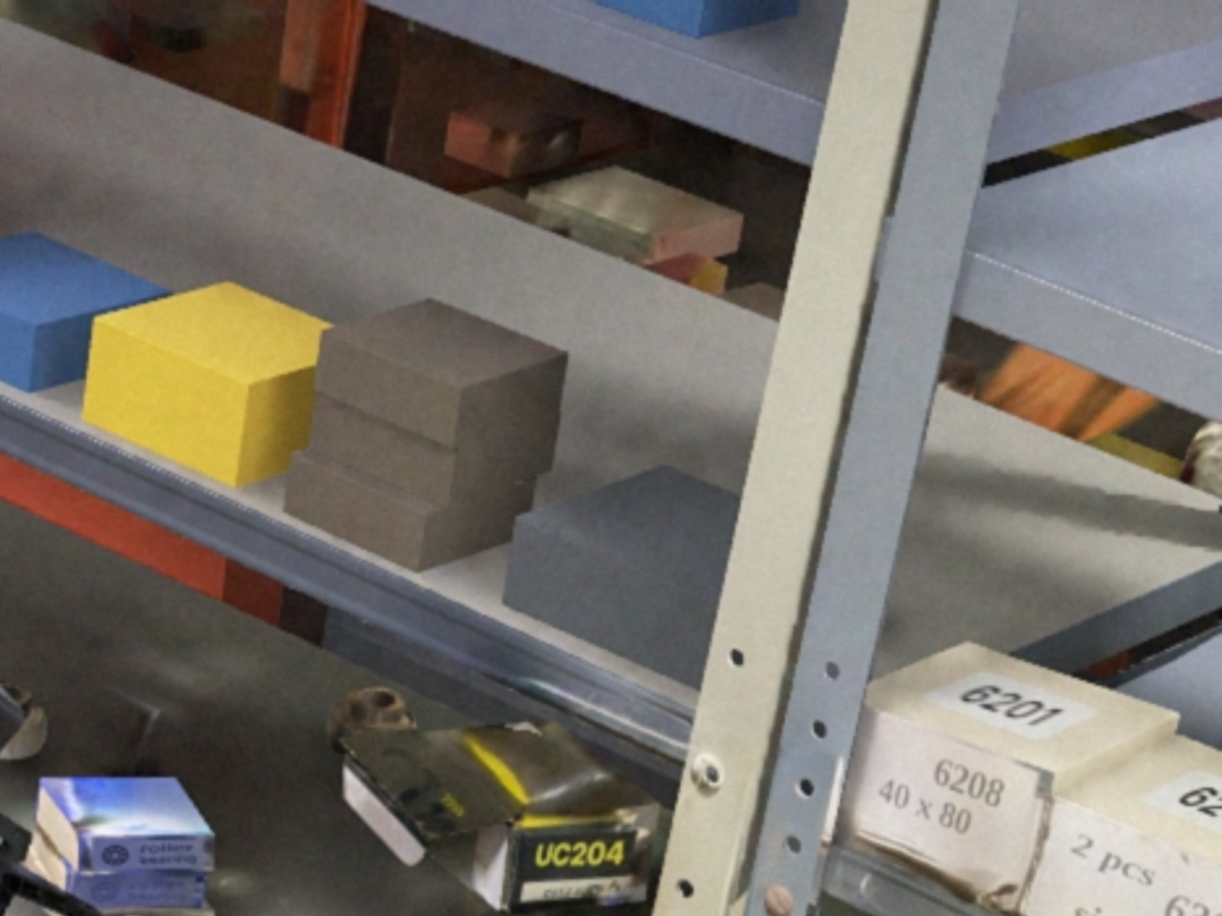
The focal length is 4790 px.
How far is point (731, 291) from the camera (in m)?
3.105
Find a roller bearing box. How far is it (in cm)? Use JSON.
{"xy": [74, 812], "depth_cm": 225.1}
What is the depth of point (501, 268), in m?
2.398
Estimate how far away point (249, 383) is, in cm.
206.4
